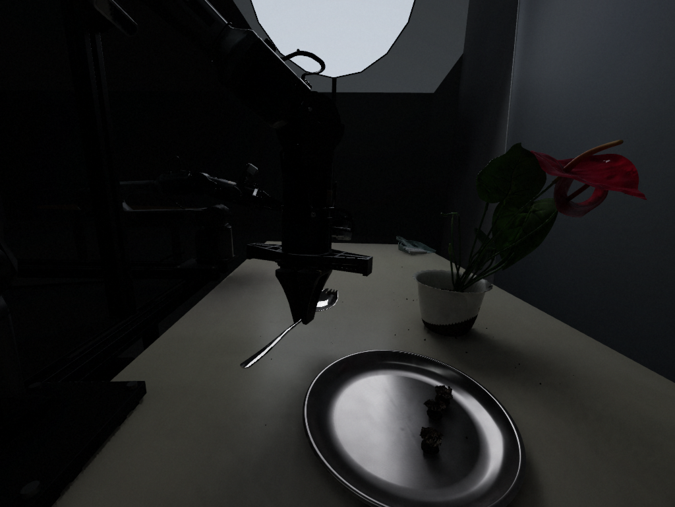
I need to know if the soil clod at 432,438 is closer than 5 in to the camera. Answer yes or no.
No.
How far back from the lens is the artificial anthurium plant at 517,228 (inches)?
15.5 in.
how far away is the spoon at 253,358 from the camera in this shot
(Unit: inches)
10.4 in.
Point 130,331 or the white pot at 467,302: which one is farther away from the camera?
Point 130,331.
